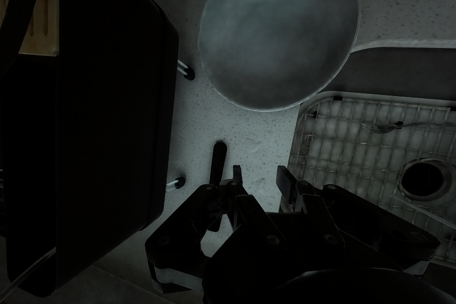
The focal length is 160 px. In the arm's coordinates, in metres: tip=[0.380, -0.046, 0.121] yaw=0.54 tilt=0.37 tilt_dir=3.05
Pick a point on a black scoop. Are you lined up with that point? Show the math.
Black scoop: at (221, 147)
Where the gripper would land: (264, 160)
Offset right in the picture ≈ -0.073 m
Offset up in the picture ≈ 0.020 m
Picture right, in the arm's axes = (cos(yaw), sin(yaw)) = (cos(0.54), sin(0.54)) = (0.858, 0.514)
Picture up, in the arm's axes = (-sin(yaw), cos(yaw)) = (-0.514, 0.858)
Move = offset right * picture right + offset up * picture up = -0.073 * (0.858, 0.514) + 0.020 * (-0.514, 0.858) = (-0.073, -0.020) m
New position = tip + move = (0.380, -0.046) + (-0.073, -0.020) = (0.307, -0.066) m
Length of the move = sqrt((-0.073)^2 + (-0.020)^2) = 0.076 m
Lined up (within 0.02 m)? 0.076 >= 0.02, so no
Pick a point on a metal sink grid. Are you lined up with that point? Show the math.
Metal sink grid: at (315, 114)
Where the gripper would land: (264, 160)
Offset right in the picture ≈ 0.115 m
Offset up in the picture ≈ 0.097 m
Picture right, in the arm's axes = (cos(yaw), sin(yaw)) = (cos(0.54), sin(0.54)) = (0.858, 0.514)
Picture up, in the arm's axes = (-sin(yaw), cos(yaw)) = (-0.514, 0.858)
Move = offset right * picture right + offset up * picture up = 0.115 * (0.858, 0.514) + 0.097 * (-0.514, 0.858) = (0.049, 0.142) m
New position = tip + move = (0.380, -0.046) + (0.049, 0.142) = (0.429, 0.096) m
Length of the move = sqrt(0.049^2 + 0.142^2) = 0.150 m
Lined up (within 0.02 m)? 0.150 >= 0.02, so no
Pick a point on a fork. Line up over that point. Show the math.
Fork: at (380, 129)
Where the gripper would land: (264, 160)
Offset right in the picture ≈ 0.260 m
Offset up in the picture ≈ 0.057 m
Picture right, in the arm's axes = (cos(yaw), sin(yaw)) = (cos(0.54), sin(0.54)) = (0.858, 0.514)
Picture up, in the arm's axes = (-sin(yaw), cos(yaw)) = (-0.514, 0.858)
Move = offset right * picture right + offset up * picture up = 0.260 * (0.858, 0.514) + 0.057 * (-0.514, 0.858) = (0.194, 0.183) m
New position = tip + move = (0.380, -0.046) + (0.194, 0.183) = (0.574, 0.137) m
Length of the move = sqrt(0.194^2 + 0.183^2) = 0.267 m
Lined up already (within 0.02 m)? 0.267 >= 0.02, so no
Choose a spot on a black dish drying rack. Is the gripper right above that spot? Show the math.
Black dish drying rack: at (172, 36)
Where the gripper would land: (264, 160)
Offset right in the picture ≈ -0.118 m
Offset up in the picture ≈ 0.169 m
Picture right, in the arm's axes = (cos(yaw), sin(yaw)) = (cos(0.54), sin(0.54)) = (0.858, 0.514)
Picture up, in the arm's axes = (-sin(yaw), cos(yaw)) = (-0.514, 0.858)
Move = offset right * picture right + offset up * picture up = -0.118 * (0.858, 0.514) + 0.169 * (-0.514, 0.858) = (-0.188, 0.084) m
New position = tip + move = (0.380, -0.046) + (-0.188, 0.084) = (0.192, 0.038) m
Length of the move = sqrt((-0.188)^2 + 0.084^2) = 0.206 m
Lined up (within 0.02 m)? 0.206 >= 0.02, so no
